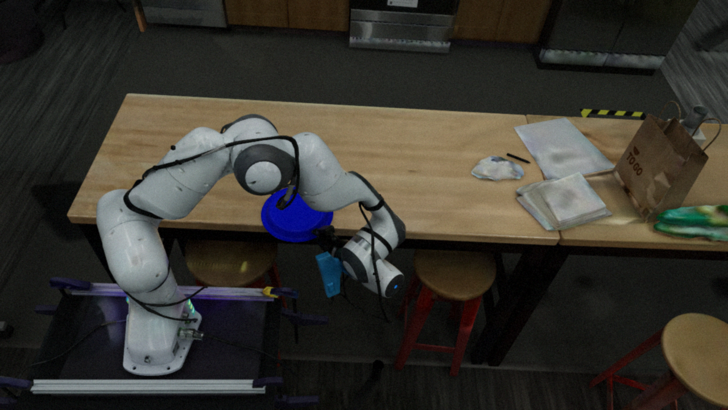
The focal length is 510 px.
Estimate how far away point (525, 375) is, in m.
2.36
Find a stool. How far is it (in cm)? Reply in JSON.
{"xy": [699, 367], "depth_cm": 169.4}
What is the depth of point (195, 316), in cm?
132.9
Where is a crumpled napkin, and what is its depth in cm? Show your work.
Position in the image: (499, 167)
Edge pixels: (475, 164), (523, 173)
Apparent size = √((523 − 475)² + (173 − 164)²) = 49 px
Physical size ≈ 16.6 cm
Depth = focal length × physical size ÷ apparent size = 510 × 16.6 ÷ 49 = 172.8 cm
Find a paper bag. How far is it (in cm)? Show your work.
Position in the image: (645, 162)
Edge pixels: (630, 141), (696, 179)
Apparent size = √((696 − 630)² + (179 − 141)²) = 76 px
Physical size ≈ 22.6 cm
Depth = focal length × physical size ÷ apparent size = 510 × 22.6 ÷ 76 = 151.7 cm
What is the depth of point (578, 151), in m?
1.85
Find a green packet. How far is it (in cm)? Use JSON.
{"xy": [678, 215], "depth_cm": 157.8}
